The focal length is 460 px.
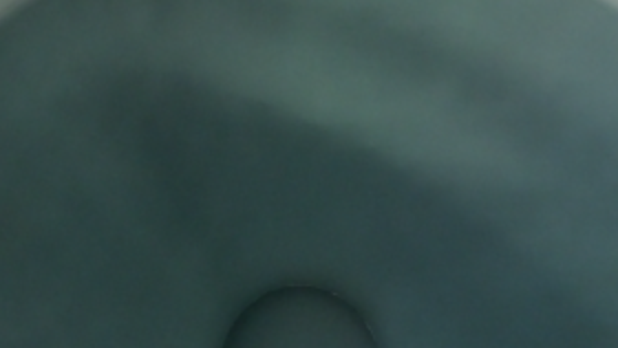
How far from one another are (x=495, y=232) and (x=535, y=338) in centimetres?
1.8

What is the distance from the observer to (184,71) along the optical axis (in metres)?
0.073

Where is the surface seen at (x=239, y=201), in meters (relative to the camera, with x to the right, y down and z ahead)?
(-0.017, 0.006, 0.110)

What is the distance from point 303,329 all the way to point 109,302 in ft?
0.274

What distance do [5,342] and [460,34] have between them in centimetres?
7.4

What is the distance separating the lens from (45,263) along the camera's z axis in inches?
2.53

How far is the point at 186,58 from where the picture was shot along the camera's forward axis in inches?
2.80

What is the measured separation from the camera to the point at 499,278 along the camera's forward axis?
87mm

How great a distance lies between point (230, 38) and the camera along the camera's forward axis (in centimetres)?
7.2

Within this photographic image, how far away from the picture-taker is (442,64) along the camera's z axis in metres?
0.073

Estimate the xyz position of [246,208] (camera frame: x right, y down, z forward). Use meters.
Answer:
(-0.016, 0.008, 0.114)

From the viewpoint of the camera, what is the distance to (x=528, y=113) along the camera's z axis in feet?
0.225

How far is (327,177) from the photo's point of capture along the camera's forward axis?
108mm

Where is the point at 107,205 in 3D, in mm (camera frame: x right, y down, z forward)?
(-34, 5, 76)

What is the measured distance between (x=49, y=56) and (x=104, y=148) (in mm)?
19

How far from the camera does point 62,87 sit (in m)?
0.058

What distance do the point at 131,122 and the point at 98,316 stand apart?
0.034 m
